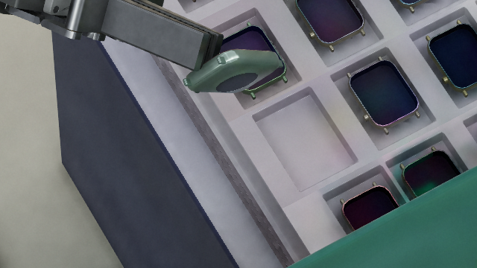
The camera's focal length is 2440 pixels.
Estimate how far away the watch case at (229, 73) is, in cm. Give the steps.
Actual size: about 4.3 cm
Edge pixels: (198, 93), (266, 50)
Size in pixels = sqrt((266 - 198)^2 + (93 - 50)^2) = 80 px
Depth = focal length * actual size / size in pixels = 2440 * 4.3 / 80 = 131.2 cm
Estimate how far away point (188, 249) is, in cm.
183.1
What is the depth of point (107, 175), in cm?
199.1
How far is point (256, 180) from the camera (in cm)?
169.7
